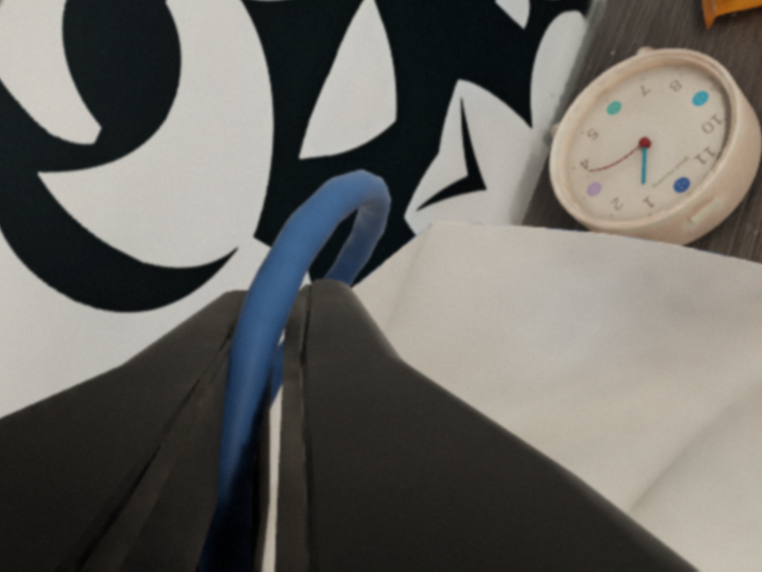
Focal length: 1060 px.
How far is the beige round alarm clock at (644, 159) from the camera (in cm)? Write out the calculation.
True size ≈ 12.1 cm
Endpoints: (567, 211), (742, 94)
Apparent size = √((742 - 567)² + (211 - 94)²) = 211 px
Distance = focal length × true size / apparent size = 1060 × 12.1 / 211 = 60.8 cm
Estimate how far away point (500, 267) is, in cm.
28.3
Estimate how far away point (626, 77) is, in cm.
67.9
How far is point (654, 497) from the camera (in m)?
0.432
